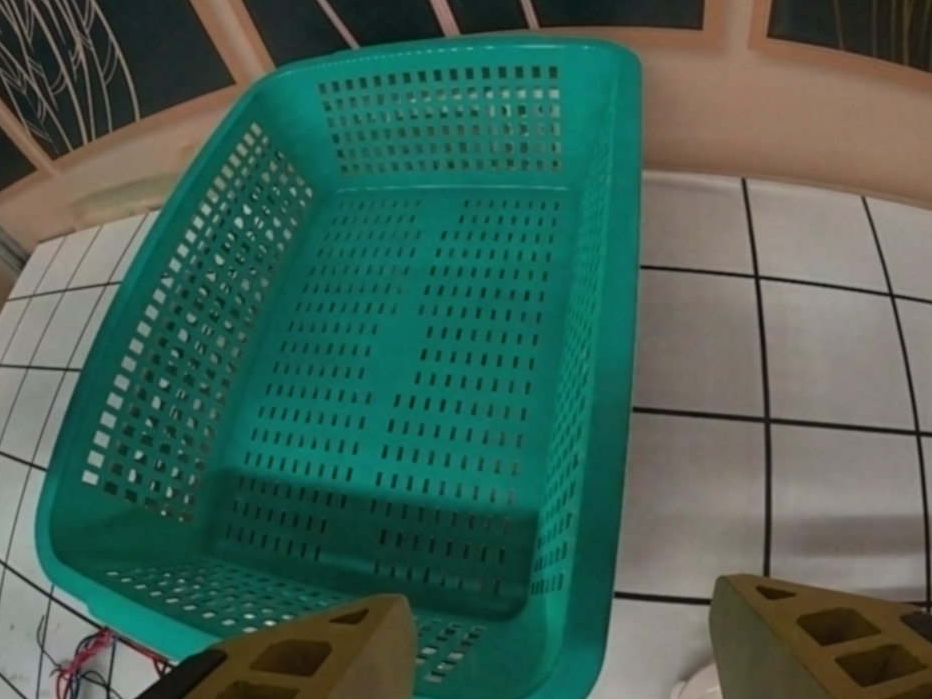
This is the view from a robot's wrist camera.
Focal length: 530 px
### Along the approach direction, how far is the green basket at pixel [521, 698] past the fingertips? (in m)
Around 0.020 m forward.

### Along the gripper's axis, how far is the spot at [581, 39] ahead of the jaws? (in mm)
265 mm ahead.

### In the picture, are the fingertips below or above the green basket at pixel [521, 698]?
The fingertips appear above the green basket at pixel [521, 698] in the picture.

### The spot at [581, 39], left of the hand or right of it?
The answer is right.

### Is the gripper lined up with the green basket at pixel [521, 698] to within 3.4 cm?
no

